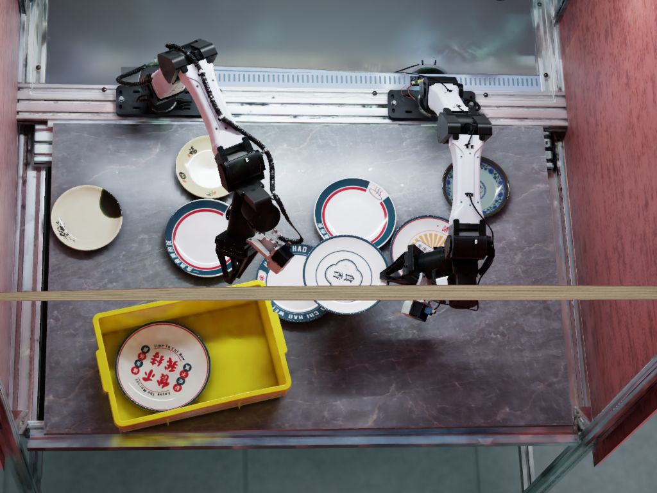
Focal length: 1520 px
- range to the spot at pixel (433, 377): 3.20 metres
- estimated depth of the white plate at (154, 367): 3.14 metres
- the cream plate at (78, 226) → the white plate at (154, 367) length: 0.36 metres
- sensor-to-cream plate at (78, 226) distance: 3.24 metres
- the spot at pixel (197, 330) depth estimate: 3.18 metres
- the spot at pixel (206, 391) camera distance: 3.13 metres
